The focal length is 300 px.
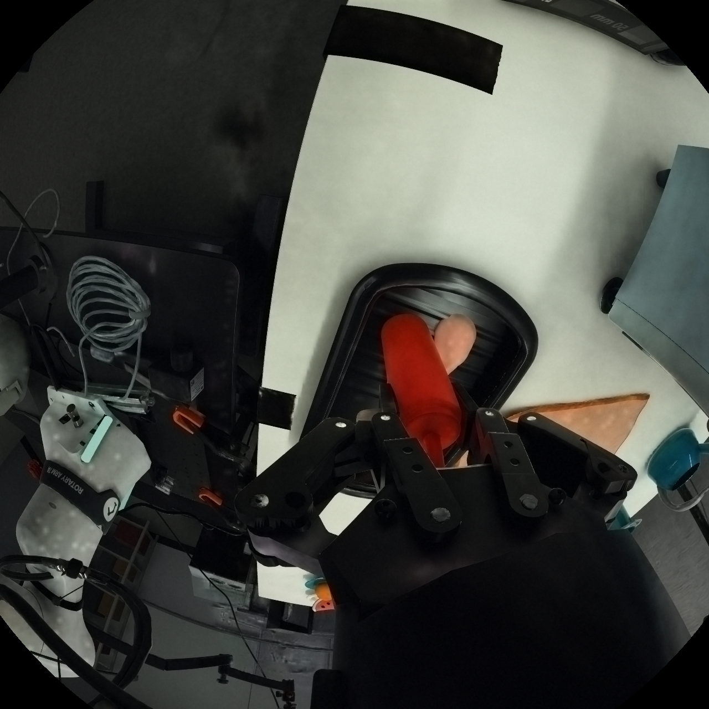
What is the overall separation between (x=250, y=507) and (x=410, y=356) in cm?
11.4

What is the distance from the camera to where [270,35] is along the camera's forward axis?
0.548 meters

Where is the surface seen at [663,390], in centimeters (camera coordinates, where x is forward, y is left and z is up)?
(26.0, -42.5, -5.0)

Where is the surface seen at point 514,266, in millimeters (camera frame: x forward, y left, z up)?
(203, -122, 67)

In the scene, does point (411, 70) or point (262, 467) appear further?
point (262, 467)

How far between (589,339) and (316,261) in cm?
25.9

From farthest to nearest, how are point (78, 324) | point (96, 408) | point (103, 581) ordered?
1. point (96, 408)
2. point (78, 324)
3. point (103, 581)

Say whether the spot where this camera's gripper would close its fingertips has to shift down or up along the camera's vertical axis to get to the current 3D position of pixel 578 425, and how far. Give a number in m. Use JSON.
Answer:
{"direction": "down", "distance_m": 0.062}

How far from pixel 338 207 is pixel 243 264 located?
0.847 m

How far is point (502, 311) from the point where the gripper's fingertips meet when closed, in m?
0.087

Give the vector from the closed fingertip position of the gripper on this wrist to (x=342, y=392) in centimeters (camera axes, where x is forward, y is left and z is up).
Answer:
(10.2, 4.8, -1.1)

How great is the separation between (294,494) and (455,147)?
213 millimetres

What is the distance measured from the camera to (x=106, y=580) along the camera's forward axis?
0.131 meters

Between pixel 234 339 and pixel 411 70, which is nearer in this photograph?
pixel 411 70

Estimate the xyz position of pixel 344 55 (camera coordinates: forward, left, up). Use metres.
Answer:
(0.129, 0.006, 0.196)

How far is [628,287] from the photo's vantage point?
16.5cm

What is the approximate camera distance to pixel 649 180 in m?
0.143

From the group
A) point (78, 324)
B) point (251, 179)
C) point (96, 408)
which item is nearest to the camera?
point (78, 324)

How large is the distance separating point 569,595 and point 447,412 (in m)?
0.108

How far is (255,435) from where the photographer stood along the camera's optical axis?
4.689 feet

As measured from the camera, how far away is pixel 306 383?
0.879 feet

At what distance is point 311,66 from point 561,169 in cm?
91.9

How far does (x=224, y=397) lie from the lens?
0.342 m

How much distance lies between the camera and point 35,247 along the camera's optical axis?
0.224 m

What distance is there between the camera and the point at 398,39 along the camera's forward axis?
0.120 meters

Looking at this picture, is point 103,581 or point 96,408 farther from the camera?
point 96,408

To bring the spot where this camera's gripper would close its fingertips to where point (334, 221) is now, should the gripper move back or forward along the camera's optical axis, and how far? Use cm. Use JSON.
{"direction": "forward", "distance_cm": 2.9}
